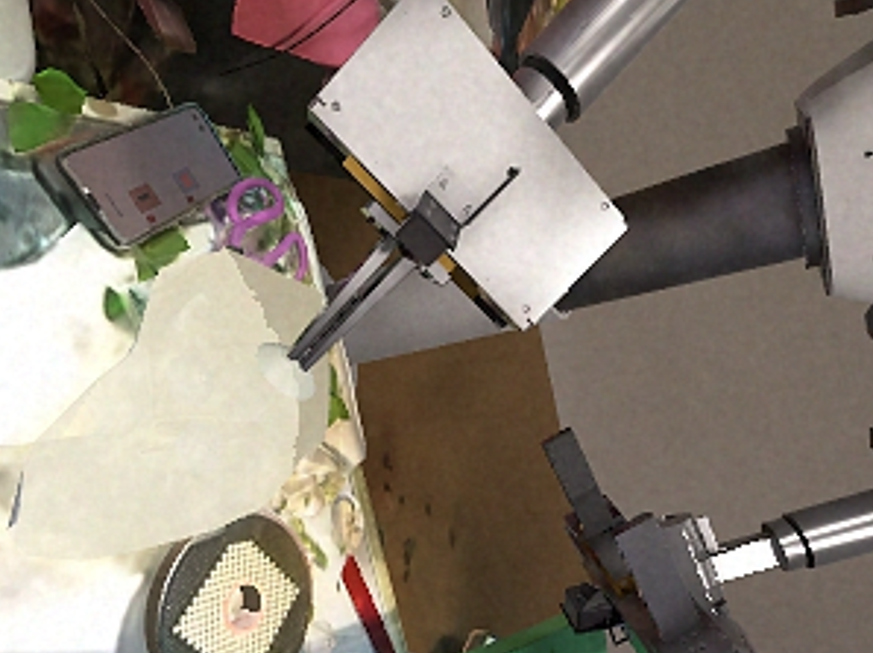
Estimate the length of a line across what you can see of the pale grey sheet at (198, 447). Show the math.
Physical span: about 15.3 cm
Opposite edges: (100, 374), (269, 500)
Span in the image = sqrt((269 - 100)^2 + (500 - 374)^2) = 211 px
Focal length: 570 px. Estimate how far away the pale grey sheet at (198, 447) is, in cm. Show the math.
Distance from the camera = focal length * physical span / span in the image = 570 * 15.3 / 211 = 41.3 cm
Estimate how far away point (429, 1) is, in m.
0.274
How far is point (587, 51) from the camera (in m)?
0.289
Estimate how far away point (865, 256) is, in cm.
61.0
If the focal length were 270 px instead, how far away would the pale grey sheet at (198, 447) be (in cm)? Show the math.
Distance from the camera = focal length * physical span / span in the image = 270 * 15.3 / 211 = 19.6 cm
